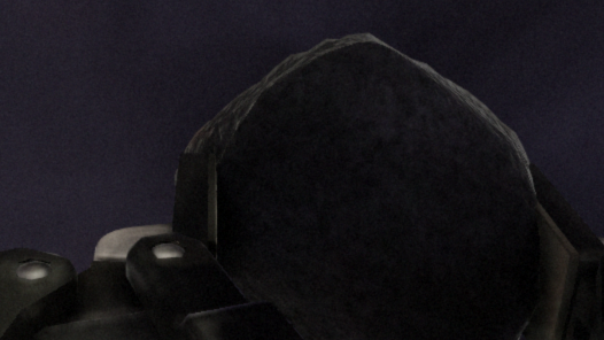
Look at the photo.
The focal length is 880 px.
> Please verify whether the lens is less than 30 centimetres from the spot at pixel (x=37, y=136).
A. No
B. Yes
B. Yes
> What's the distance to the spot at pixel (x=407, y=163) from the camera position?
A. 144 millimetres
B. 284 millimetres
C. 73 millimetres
A. 144 millimetres
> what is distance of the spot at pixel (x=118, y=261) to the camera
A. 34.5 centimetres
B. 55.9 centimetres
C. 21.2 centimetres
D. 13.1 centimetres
D. 13.1 centimetres
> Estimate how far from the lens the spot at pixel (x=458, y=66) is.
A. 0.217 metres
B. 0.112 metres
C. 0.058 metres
A. 0.217 metres
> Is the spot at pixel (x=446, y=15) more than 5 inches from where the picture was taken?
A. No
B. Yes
B. Yes
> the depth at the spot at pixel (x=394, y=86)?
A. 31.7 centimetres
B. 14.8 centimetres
B. 14.8 centimetres
